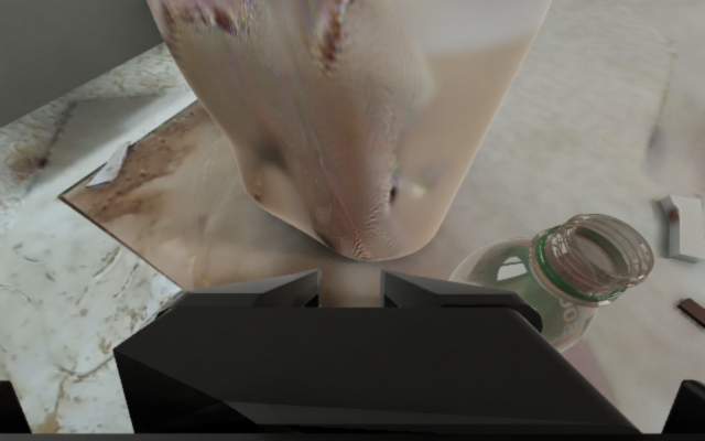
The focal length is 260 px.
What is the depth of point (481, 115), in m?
0.159
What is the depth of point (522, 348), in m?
0.039
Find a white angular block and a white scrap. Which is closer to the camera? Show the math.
White angular block: pixel (692, 251), depth ≈ 29.7 cm
White scrap: pixel (109, 175), depth ≈ 38.5 cm
Comparison: 29.7 < 38.5
Closer to the camera: white angular block
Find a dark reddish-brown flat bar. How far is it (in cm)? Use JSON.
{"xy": [689, 304], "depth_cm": 27.5}
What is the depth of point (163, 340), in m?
0.043
